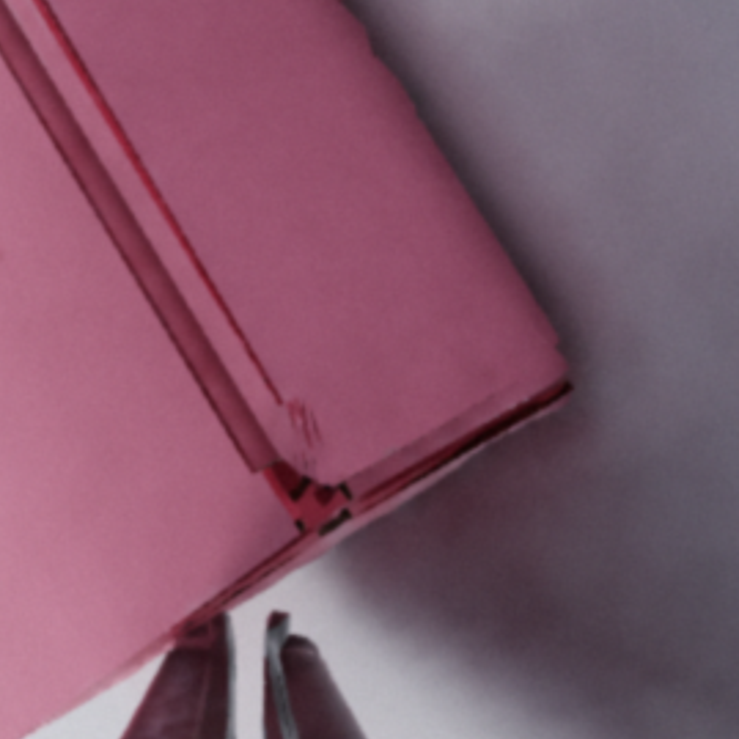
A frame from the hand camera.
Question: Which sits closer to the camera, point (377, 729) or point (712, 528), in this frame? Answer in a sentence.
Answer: In the depth comparison of point (377, 729) and point (712, 528), the closer one is point (712, 528).

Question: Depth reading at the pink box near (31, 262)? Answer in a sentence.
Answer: By my estimate, the pink box near (31, 262) is 4.6 in from the camera.

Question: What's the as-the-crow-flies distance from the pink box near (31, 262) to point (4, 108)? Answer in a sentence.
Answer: distance from the pink box near (31, 262) to point (4, 108) is roughly 0.5 in

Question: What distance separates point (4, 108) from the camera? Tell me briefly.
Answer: The depth of point (4, 108) is 4.3 in.

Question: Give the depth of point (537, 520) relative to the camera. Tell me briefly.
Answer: Point (537, 520) is at a depth of 4.8 in.

